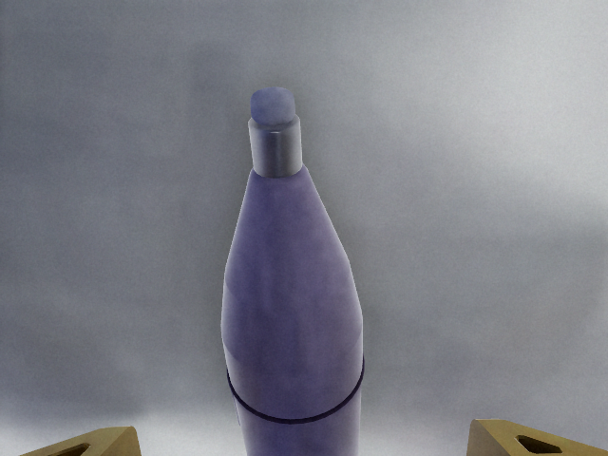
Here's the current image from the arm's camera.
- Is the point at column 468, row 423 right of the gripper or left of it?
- Right
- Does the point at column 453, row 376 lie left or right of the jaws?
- Right
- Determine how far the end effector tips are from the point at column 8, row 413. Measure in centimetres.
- Approximately 6 cm
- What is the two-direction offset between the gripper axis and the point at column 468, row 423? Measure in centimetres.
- Right by 4 cm; down by 1 cm
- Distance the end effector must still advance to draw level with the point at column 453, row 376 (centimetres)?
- Approximately 1 cm
